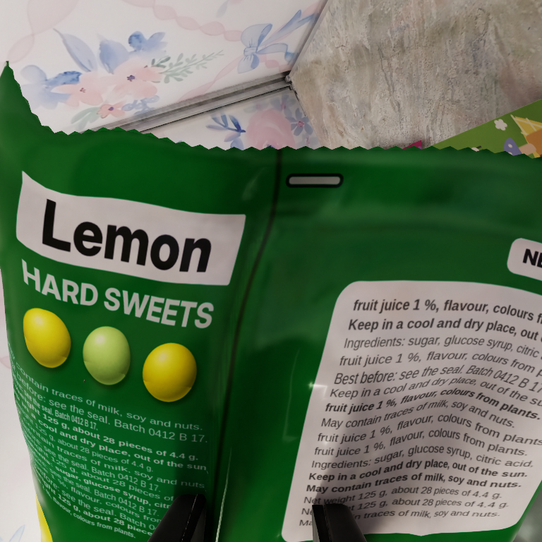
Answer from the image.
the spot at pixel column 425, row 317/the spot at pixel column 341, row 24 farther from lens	The spot at pixel column 341, row 24.
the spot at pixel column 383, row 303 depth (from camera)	67mm.
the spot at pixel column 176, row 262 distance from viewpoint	69mm.
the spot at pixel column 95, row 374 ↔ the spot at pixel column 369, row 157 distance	64mm.
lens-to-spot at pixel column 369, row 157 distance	62mm.
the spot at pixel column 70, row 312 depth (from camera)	74mm.
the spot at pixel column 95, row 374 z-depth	75mm.
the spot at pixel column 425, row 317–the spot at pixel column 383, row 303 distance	8mm.
